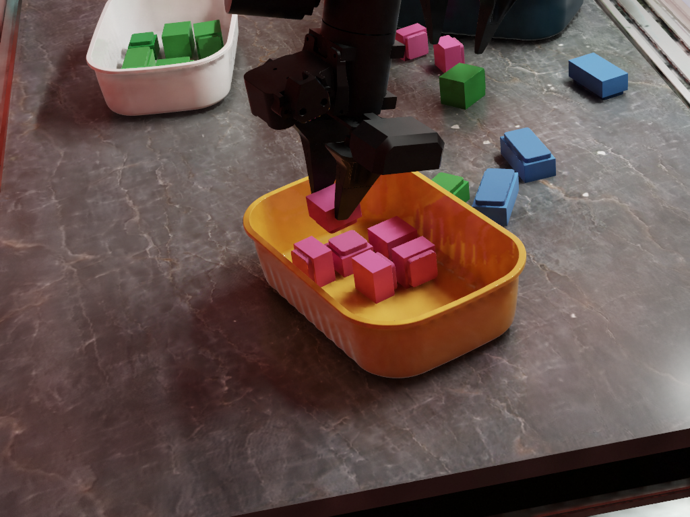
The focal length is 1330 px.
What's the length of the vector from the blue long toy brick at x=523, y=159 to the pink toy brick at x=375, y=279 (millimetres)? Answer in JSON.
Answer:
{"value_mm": 235}
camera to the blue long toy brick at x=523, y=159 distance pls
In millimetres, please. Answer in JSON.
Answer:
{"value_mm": 1253}
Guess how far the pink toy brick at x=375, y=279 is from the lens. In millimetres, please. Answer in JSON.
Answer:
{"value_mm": 1102}
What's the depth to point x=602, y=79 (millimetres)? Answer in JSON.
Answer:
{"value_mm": 1369}
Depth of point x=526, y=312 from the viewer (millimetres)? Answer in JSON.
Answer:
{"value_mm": 1087}
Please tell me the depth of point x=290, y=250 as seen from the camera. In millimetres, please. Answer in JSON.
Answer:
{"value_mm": 1190}
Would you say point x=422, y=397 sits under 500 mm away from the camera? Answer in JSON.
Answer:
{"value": false}
